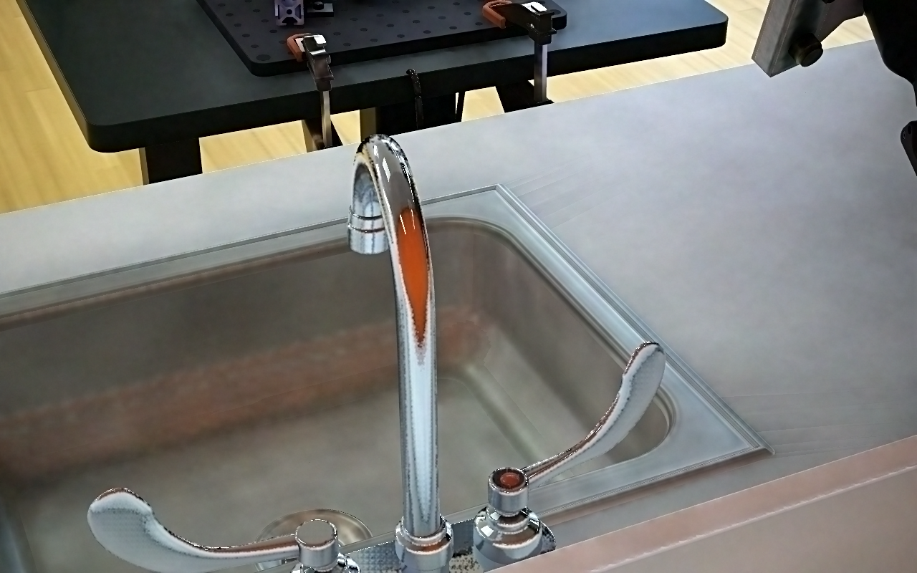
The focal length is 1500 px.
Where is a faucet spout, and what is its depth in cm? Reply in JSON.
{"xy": [390, 181], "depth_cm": 64.9}
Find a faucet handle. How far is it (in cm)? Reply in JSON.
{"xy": [127, 538], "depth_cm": 68.3}
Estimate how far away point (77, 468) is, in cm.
103.1
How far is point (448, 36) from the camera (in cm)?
133.4
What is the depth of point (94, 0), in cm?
141.9
